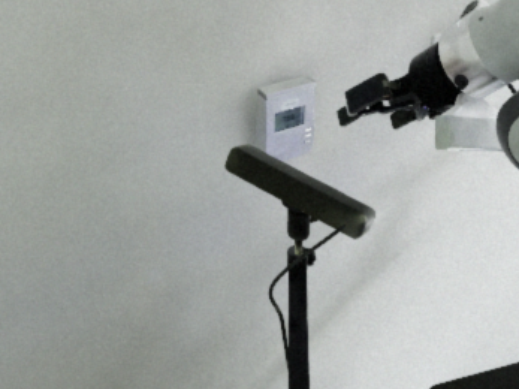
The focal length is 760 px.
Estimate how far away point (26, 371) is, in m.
1.059
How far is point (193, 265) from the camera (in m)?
1.128
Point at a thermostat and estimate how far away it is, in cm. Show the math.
Position in the image: (281, 117)
Edge pixels: (255, 118), (315, 118)
Apparent span = 315 - 255 = 60 px
Actual span ≈ 8.6 cm
Distance = focal length · actual span / apparent span = 760 · 8.6 / 60 = 108.9 cm
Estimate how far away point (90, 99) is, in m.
0.889
